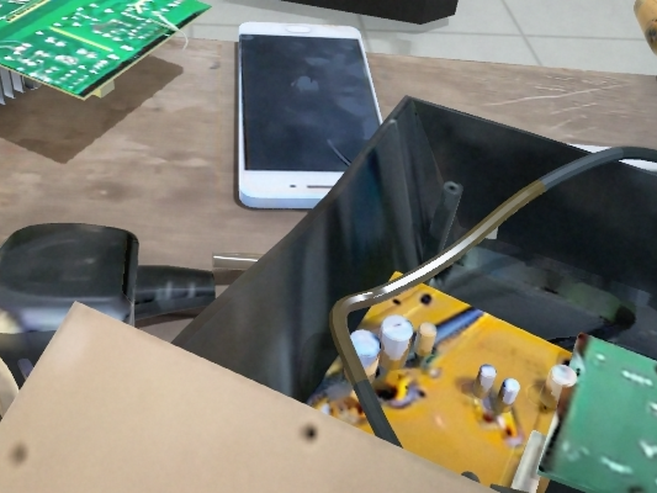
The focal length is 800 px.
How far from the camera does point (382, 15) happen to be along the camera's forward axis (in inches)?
57.38

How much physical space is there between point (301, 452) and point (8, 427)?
2.46 inches

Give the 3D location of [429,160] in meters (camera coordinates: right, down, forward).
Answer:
(0.040, -0.034, 0.313)

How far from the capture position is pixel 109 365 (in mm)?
174

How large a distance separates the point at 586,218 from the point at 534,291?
0.04 meters

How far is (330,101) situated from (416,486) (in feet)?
0.82

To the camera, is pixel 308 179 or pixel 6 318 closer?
pixel 6 318

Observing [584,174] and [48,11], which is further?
[48,11]

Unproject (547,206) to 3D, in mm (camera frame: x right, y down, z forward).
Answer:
(86, -16, 312)

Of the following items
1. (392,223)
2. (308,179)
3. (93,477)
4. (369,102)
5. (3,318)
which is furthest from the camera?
(369,102)

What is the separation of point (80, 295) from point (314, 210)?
8.1 cm

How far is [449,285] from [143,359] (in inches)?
6.34

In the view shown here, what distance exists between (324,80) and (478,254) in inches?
5.10

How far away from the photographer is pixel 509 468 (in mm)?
224

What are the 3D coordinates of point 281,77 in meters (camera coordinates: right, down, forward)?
(-0.023, -0.084, 0.396)

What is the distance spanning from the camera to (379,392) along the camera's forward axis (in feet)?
0.78

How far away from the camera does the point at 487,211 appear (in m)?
0.33

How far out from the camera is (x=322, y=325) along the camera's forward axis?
0.25 meters

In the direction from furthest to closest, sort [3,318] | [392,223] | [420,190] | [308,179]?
1. [308,179]
2. [420,190]
3. [392,223]
4. [3,318]

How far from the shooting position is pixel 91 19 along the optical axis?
1.166ft

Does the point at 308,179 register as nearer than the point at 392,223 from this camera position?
No

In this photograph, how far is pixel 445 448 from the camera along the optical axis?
22.7 cm

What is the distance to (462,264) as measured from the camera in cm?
31.9
